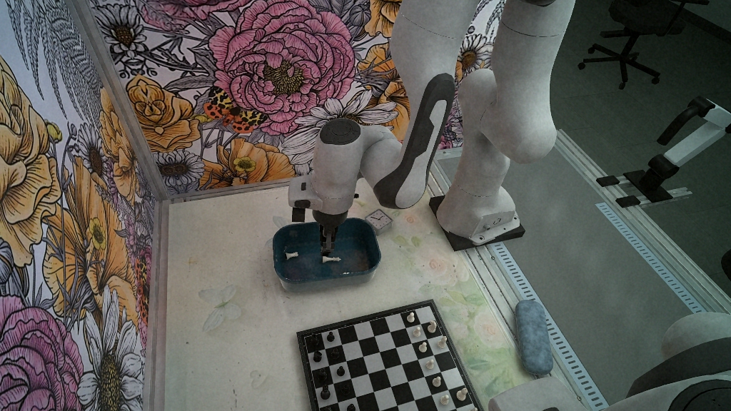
1.3 inches wide hole, the blue grey glasses case pass or not
no
How far is the blue grey glasses case from me, looking through this camera? Reply in plain English.
Judging by eye, the blue grey glasses case is 34.8 inches from the camera.
The length of the blue grey glasses case is what? Reply in plain English.
At its longest, the blue grey glasses case measures roughly 6.3 inches.
